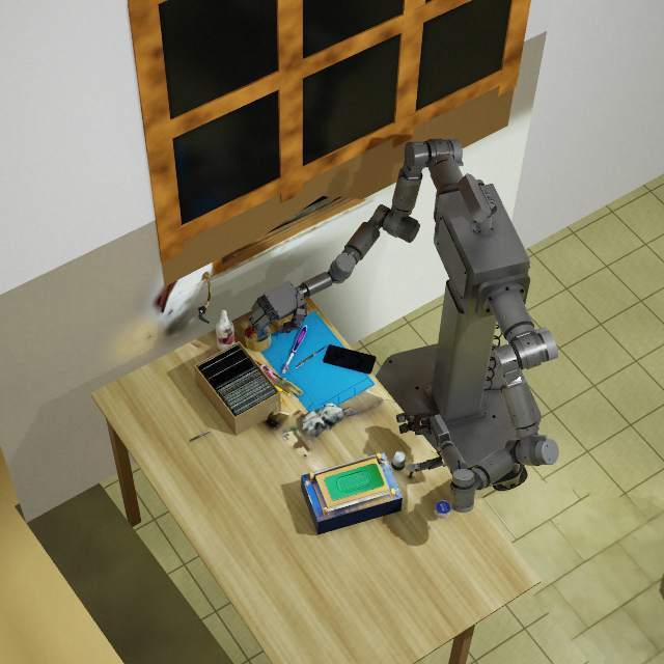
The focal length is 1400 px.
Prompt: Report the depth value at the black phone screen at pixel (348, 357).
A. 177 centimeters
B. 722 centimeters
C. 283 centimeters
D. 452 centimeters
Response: D.

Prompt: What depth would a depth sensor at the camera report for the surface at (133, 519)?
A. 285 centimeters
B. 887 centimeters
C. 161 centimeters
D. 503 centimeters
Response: D.

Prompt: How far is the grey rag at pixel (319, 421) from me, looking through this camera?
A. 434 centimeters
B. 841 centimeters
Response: A.

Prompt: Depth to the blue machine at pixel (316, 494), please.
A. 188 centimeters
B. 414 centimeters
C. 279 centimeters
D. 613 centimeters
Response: B.

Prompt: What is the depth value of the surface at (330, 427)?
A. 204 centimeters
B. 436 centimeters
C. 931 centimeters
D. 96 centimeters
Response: B.

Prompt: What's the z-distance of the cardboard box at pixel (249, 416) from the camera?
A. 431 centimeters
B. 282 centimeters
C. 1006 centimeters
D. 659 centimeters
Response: A.

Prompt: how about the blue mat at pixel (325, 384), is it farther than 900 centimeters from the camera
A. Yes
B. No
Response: B.

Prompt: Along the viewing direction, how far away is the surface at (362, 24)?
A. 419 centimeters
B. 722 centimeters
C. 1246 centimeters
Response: A.

